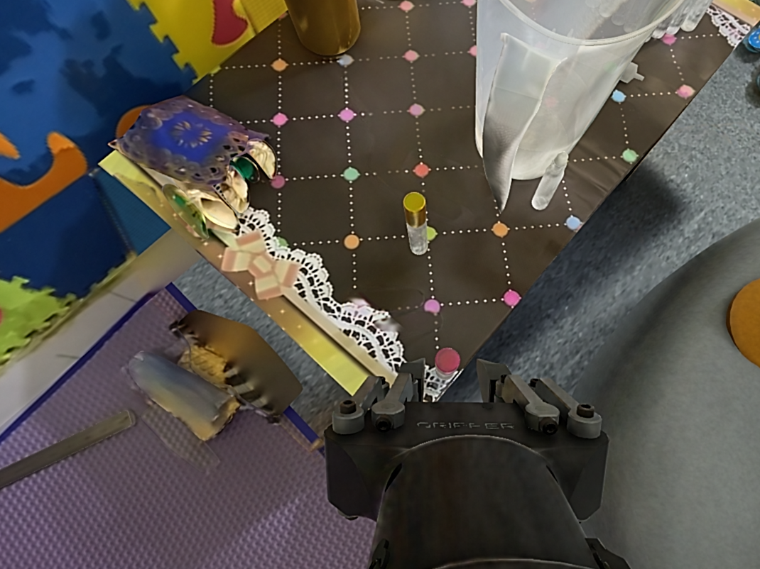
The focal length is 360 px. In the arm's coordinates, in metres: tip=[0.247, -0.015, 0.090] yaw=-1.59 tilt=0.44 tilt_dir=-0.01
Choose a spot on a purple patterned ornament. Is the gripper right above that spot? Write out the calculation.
Purple patterned ornament: at (182, 125)
Going straight down, the gripper lands at: (450, 364)
Gap right in the picture ≈ -0.251 m
Gap up in the picture ≈ 0.231 m
Picture right, in the arm's axes = (cos(yaw), sin(yaw)) = (cos(-1.59), sin(-1.59)) = (-0.019, -1.000)
Picture up, in the arm's axes = (-sin(yaw), cos(yaw)) = (1.000, -0.019)
Move = gap right × picture right + gap up × picture up = -0.251 × (-0.019, -1.000) + 0.231 × (1.000, -0.019) = (0.236, 0.247) m
Goal = tip + move = (0.247, -0.015) + (0.236, 0.247) = (0.483, 0.232) m
Length of the move = √(0.236² + 0.247²) = 0.342 m
Lined up (within 0.02 m)? 0.342 ≥ 0.02, so no
